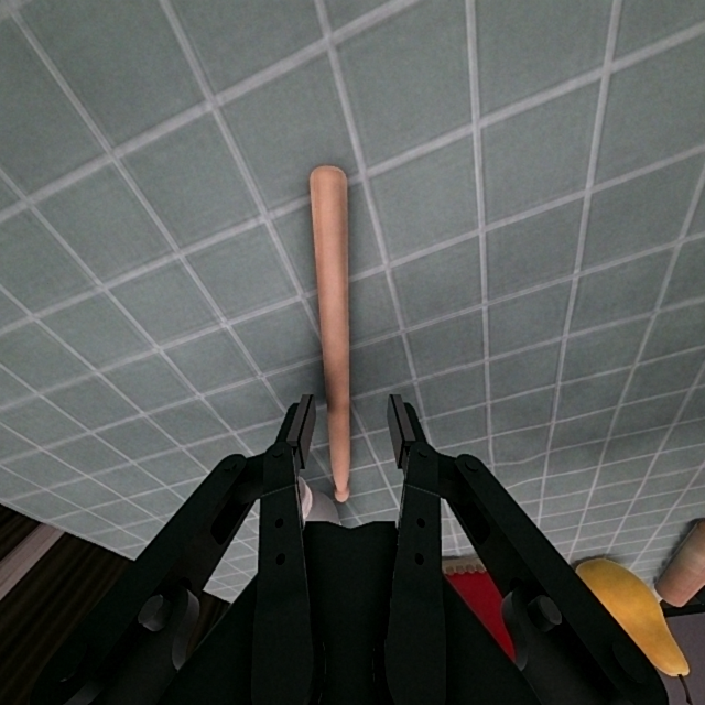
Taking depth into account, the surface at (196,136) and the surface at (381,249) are 9 centimetres apart.
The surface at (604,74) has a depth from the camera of 8 centimetres.
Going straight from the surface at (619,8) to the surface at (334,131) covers 11 centimetres.
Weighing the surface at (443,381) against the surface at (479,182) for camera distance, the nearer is the surface at (479,182).
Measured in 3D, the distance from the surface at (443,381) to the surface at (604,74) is 15 centimetres.
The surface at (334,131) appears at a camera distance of 9 centimetres.
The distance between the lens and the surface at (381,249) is 11 centimetres.
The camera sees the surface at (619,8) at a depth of 7 centimetres.
